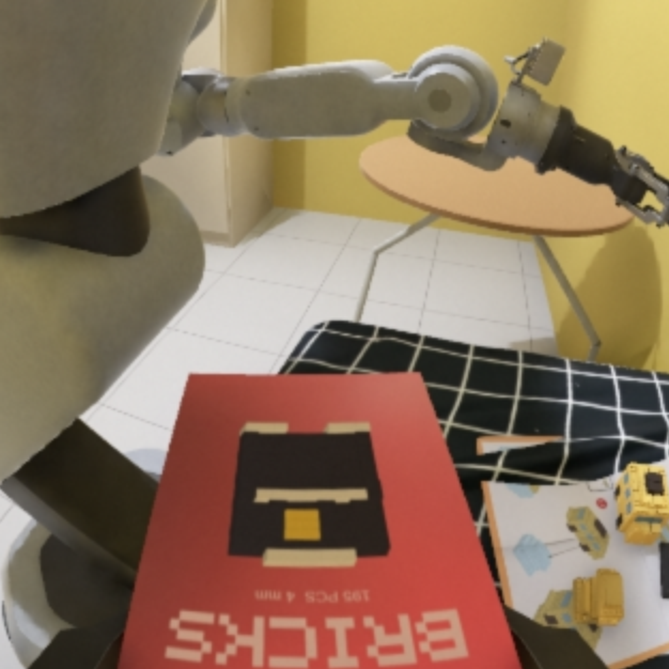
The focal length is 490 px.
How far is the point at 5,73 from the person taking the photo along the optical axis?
0.172 m

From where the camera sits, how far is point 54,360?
288 mm

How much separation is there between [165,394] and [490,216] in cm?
104.5

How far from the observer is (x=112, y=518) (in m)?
0.555

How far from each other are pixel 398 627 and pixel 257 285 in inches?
72.48

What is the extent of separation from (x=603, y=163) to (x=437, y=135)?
16.4 cm

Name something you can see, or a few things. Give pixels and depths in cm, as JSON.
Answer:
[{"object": "yellow toy brick minibus", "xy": [631, 492], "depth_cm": 25.6}, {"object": "paper instruction manual", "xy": [571, 524], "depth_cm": 26.7}]

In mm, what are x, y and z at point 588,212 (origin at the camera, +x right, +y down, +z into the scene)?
(453, -200, 773)

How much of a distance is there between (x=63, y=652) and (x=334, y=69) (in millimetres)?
473

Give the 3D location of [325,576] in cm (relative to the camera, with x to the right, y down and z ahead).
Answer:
(-0.1, 5.3, 9.9)

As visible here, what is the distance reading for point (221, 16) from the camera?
1.520 meters

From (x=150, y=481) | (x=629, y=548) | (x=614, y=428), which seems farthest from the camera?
(x=150, y=481)

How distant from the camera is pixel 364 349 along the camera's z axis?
410 mm

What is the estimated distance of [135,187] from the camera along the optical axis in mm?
311

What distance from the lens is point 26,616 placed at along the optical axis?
555 millimetres

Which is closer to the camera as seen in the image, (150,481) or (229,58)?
(150,481)

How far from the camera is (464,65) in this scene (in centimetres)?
38.3

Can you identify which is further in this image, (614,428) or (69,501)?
(69,501)
